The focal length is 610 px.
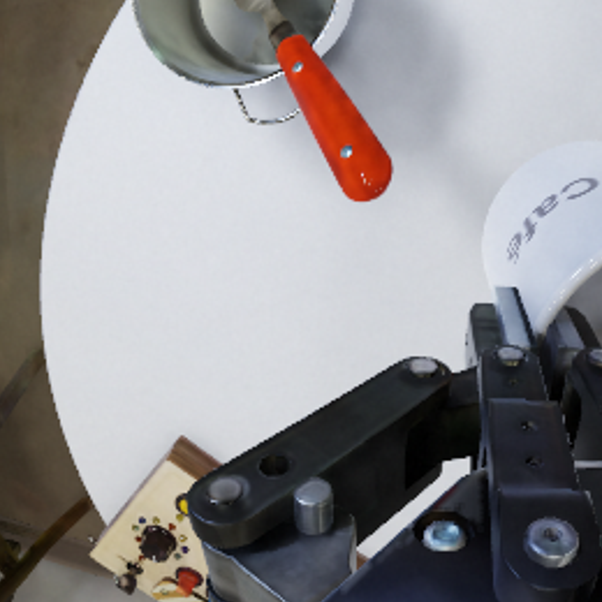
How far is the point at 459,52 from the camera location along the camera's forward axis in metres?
0.285

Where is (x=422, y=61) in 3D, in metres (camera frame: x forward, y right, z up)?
(0.291, 0.059, 0.123)

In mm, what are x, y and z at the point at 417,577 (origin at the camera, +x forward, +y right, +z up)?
(71, 14, -35)

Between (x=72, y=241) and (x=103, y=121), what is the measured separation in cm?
8.0

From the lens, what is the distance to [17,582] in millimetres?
1151

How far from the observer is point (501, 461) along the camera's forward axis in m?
0.082

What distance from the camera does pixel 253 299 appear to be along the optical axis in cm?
36.3

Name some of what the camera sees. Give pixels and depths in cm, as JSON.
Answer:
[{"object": "red-handled utensil", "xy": [366, 179], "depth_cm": 18.7}]

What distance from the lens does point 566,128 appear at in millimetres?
289

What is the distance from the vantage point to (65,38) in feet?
3.456

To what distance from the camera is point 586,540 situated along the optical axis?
0.063 metres

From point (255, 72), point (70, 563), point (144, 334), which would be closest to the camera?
point (255, 72)

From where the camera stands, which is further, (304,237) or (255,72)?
(304,237)

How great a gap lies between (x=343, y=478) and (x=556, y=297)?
0.222ft

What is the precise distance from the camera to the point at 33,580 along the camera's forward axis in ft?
4.784

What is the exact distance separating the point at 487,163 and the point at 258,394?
0.660ft

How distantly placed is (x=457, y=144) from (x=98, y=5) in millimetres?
974

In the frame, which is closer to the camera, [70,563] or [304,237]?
[304,237]
